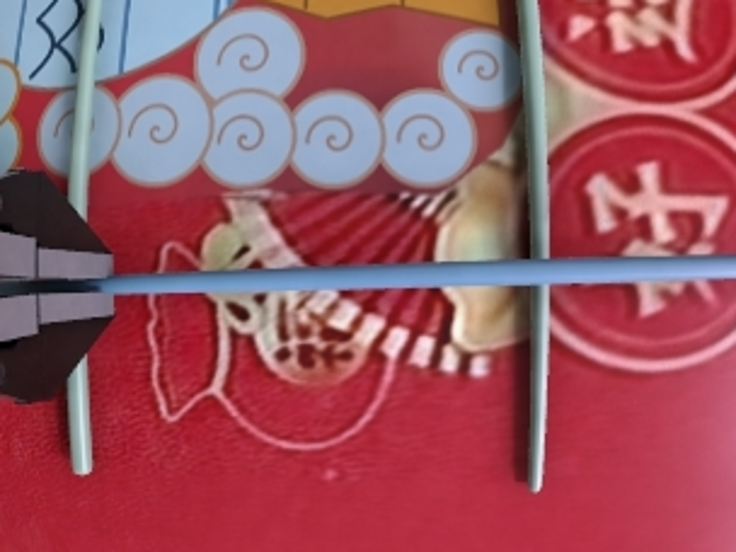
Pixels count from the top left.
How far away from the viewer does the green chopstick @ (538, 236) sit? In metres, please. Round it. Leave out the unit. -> 0.16
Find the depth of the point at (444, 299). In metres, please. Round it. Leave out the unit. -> 0.17
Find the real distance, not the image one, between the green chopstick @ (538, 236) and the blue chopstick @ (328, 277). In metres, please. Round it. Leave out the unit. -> 0.06
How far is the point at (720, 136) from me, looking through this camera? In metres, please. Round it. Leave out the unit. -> 0.17
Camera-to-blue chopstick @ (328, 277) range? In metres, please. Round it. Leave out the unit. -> 0.15
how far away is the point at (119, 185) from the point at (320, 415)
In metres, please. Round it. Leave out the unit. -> 0.09
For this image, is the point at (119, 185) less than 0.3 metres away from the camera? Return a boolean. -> True
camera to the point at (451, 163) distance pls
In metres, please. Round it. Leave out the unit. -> 0.17
